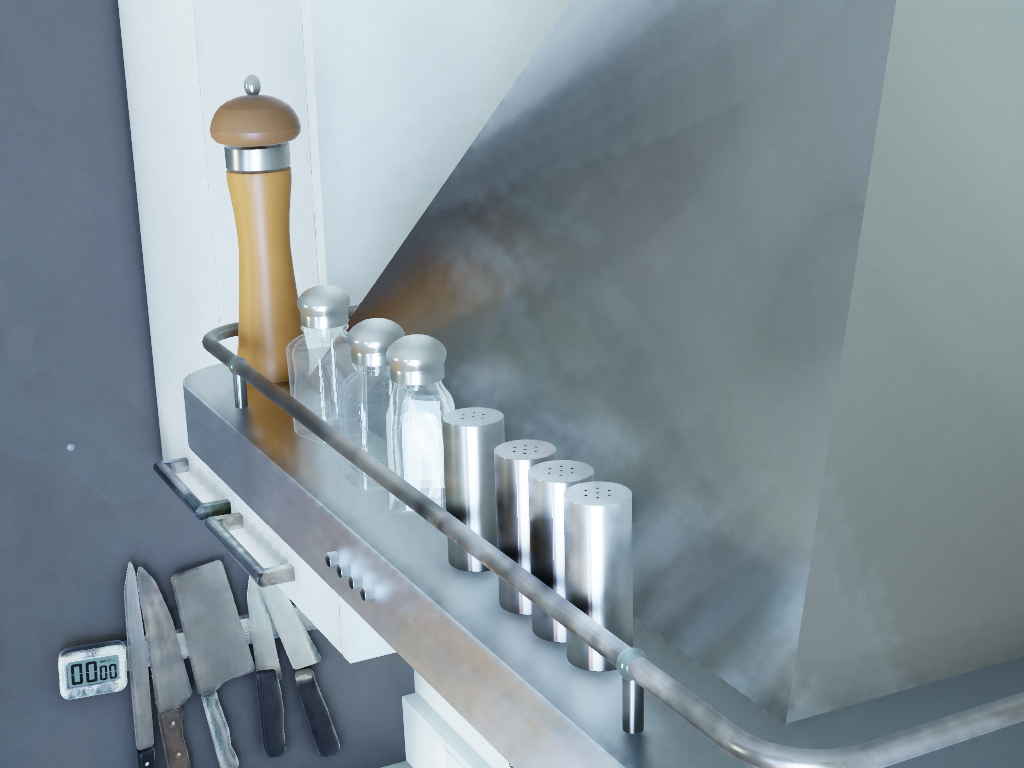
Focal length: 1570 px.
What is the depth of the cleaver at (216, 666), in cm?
203.3
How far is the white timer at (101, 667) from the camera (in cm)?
187.5
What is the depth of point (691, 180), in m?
0.85
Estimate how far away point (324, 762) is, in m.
2.14
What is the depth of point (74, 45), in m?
1.76
